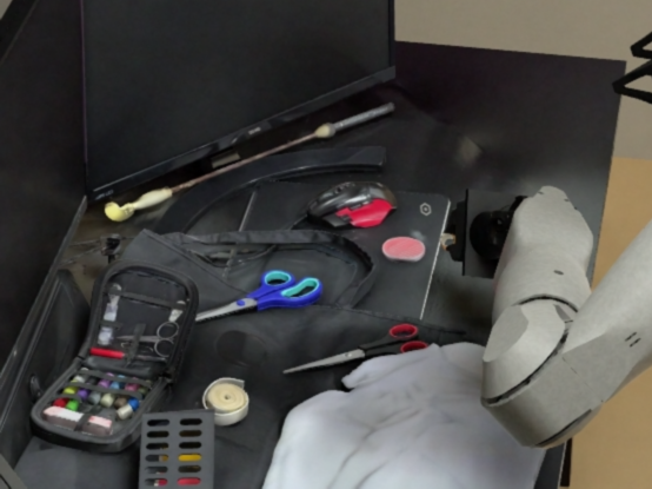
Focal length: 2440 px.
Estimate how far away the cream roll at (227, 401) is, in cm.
291.7
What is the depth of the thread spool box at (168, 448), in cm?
264.1
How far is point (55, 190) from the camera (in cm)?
287.5
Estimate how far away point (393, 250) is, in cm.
310.3
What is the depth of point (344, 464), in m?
2.70
